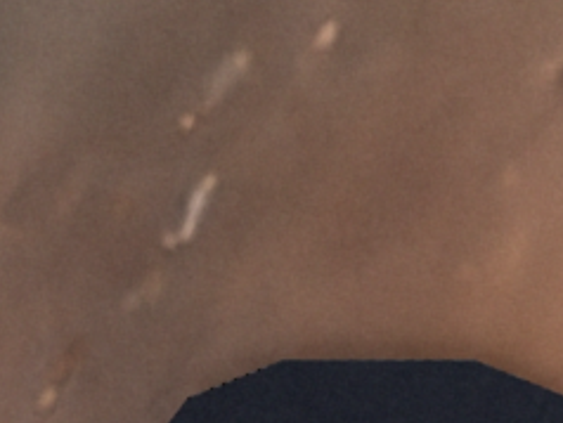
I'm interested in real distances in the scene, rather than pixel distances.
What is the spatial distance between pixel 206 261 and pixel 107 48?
3.0 cm

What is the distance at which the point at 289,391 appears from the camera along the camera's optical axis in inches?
6.87

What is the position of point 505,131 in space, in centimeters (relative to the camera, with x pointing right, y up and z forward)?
(2.8, 1.0, 17.6)

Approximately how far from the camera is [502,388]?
17.3cm

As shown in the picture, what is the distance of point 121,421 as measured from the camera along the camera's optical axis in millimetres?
179

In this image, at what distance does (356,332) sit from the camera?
17.7 cm

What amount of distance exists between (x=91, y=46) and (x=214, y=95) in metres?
0.017

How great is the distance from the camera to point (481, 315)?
0.578ft

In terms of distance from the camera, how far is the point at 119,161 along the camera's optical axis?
17.9 cm

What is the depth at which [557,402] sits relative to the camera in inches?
6.79

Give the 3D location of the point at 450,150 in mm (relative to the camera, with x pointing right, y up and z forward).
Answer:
(22, 8, 176)

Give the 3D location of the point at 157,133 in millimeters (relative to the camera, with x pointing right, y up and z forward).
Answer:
(-16, 10, 179)

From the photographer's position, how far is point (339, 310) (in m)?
0.177

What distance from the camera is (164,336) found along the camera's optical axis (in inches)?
7.04
